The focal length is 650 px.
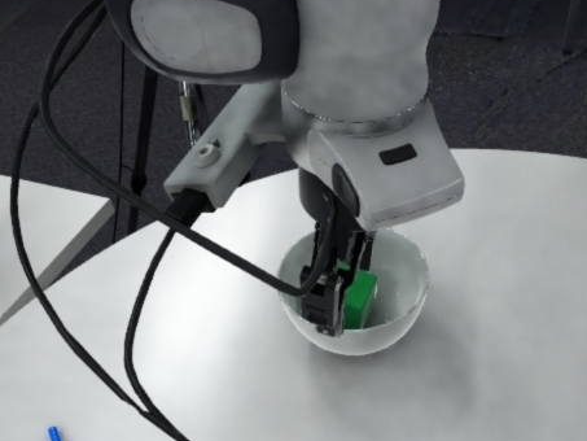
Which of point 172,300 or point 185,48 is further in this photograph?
point 172,300

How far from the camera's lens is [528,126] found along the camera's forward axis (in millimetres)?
2172

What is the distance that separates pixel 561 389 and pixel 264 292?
334mm

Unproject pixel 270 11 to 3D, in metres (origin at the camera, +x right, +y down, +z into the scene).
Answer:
(-0.011, -0.101, 0.318)

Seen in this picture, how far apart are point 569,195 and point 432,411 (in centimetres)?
37.1

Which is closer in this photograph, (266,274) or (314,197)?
(266,274)

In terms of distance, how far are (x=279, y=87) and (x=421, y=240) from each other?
38.4 centimetres

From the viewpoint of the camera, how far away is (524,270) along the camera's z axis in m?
0.732

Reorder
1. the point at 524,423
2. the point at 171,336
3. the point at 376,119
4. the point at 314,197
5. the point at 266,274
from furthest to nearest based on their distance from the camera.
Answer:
the point at 171,336 > the point at 524,423 > the point at 314,197 > the point at 376,119 > the point at 266,274

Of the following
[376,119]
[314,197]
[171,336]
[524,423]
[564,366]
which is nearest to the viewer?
[376,119]

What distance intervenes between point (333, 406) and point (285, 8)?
422 millimetres

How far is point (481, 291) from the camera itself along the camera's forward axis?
0.717 meters

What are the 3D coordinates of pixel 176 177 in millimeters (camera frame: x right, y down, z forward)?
(-73, -27, 411)

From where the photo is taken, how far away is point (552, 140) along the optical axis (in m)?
2.100

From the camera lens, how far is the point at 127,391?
67.0 cm

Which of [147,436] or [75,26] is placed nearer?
[75,26]

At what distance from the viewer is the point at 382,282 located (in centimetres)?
71.6

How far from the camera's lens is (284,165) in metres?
2.154

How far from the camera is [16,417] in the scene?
66.2cm

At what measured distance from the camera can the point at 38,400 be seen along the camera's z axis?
67.5 cm

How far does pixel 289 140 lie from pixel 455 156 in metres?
0.548

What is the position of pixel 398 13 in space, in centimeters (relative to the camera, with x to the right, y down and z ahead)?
(5.2, -10.1, 32.1)
